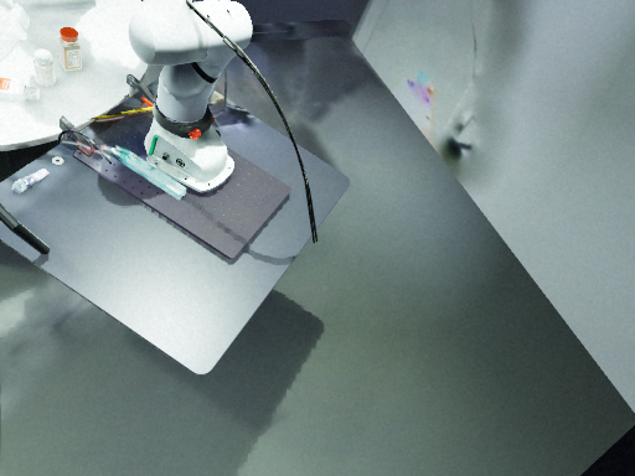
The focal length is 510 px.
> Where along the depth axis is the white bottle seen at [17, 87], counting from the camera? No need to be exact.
1.3 m
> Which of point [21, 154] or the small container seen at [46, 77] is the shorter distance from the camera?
the small container seen at [46, 77]
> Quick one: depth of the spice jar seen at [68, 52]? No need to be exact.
1.3 m
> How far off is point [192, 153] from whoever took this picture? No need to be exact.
1.2 m
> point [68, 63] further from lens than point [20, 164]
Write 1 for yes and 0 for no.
0
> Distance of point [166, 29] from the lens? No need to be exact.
0.9 m
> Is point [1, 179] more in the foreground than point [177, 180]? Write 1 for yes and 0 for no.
0
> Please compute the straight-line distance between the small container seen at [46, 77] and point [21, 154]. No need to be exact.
0.8 m
